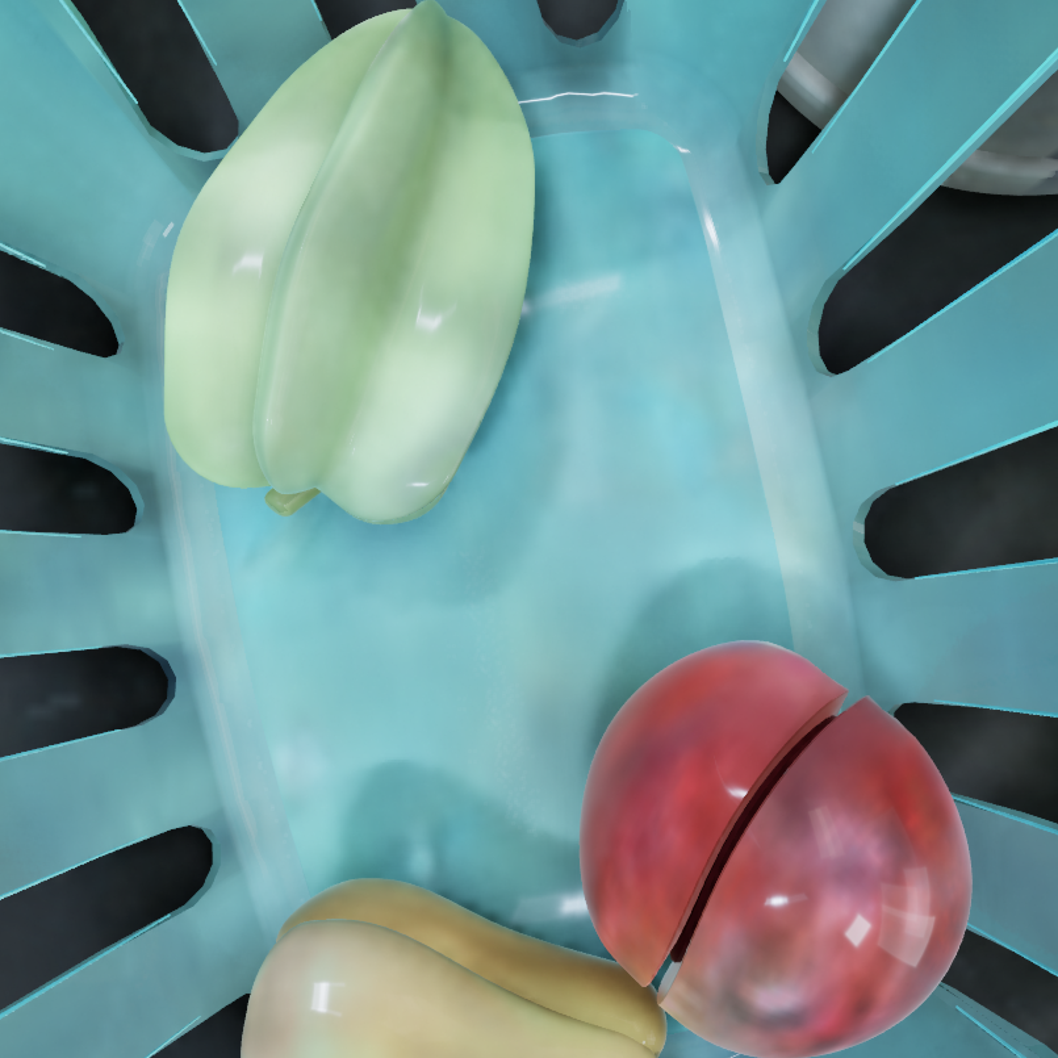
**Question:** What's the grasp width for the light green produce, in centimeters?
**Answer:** 4.9cm

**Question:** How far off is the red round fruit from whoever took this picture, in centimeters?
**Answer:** 7.5cm

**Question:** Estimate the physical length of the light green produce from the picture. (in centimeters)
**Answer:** 7.3cm

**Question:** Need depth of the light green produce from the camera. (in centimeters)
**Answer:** 8.6cm

